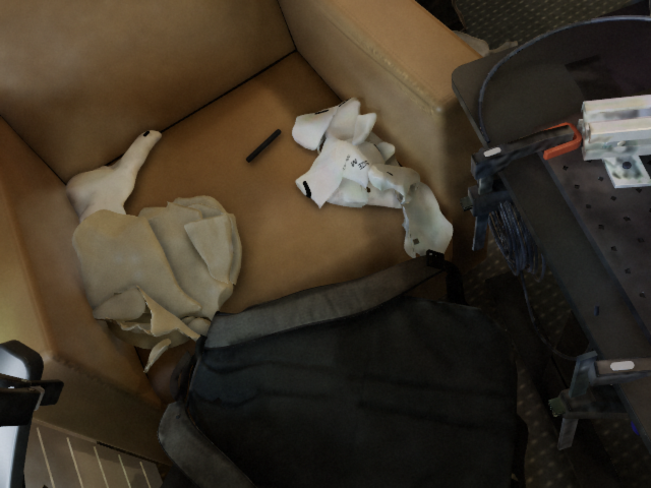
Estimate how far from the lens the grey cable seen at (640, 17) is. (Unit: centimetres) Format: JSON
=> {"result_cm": 60.8}
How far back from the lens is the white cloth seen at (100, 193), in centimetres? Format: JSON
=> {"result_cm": 107.4}
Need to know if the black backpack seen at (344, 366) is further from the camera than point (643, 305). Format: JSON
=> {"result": true}
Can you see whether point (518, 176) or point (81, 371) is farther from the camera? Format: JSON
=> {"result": "point (81, 371)"}
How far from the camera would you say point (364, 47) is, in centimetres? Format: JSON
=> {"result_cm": 86.0}
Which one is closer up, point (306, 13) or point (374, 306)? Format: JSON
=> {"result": "point (374, 306)"}
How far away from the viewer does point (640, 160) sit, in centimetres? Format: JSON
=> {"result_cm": 57.9}
